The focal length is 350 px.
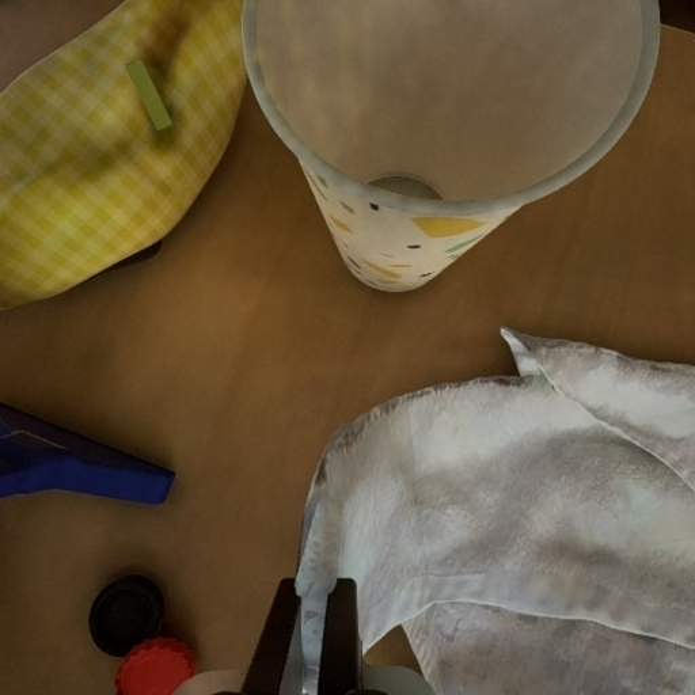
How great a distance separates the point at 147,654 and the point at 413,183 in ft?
0.809

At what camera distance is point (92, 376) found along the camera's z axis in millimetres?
179

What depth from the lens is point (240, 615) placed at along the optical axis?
16.2 cm

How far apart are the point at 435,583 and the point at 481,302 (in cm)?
12.8

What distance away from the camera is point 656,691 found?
0.151 meters

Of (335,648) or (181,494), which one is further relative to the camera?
(181,494)

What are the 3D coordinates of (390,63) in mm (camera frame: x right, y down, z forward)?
(15, -100, 125)

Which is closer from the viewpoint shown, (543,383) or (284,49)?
(284,49)

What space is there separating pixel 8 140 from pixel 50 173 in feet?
0.074

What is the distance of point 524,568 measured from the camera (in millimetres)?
154

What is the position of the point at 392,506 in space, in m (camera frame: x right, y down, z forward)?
(0.016, 0.058, 0.128)

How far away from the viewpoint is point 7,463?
0.433 feet

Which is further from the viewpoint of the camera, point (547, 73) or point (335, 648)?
point (547, 73)

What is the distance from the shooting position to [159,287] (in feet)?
0.605

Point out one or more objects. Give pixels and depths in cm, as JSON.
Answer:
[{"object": "blue upright game board", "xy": [57, 463], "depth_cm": 14.6}, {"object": "black circle", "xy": [116, 604], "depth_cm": 16.0}]

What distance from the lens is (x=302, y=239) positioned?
18.6cm

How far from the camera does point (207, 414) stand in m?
0.175

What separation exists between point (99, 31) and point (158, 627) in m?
0.259
